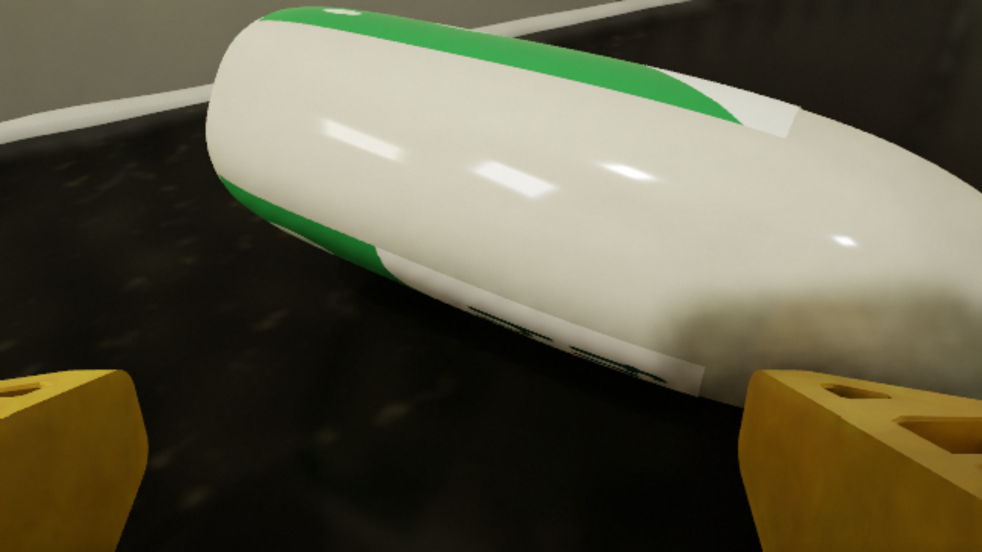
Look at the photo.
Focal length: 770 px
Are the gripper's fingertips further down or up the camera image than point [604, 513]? up
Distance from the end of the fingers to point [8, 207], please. approx. 0.159m
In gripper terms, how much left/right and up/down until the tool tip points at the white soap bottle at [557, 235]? right by 0.015m / up by 0.017m
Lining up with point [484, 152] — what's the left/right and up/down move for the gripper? right by 0.006m / up by 0.025m
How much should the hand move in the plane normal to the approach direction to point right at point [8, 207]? left by 0.117m / down by 0.017m
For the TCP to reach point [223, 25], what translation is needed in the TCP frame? left by 0.078m / up by 0.016m / forward by 0.176m
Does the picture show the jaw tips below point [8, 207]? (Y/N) Y
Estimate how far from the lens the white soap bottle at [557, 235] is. approx. 0.097m
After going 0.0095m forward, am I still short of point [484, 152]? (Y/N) Y
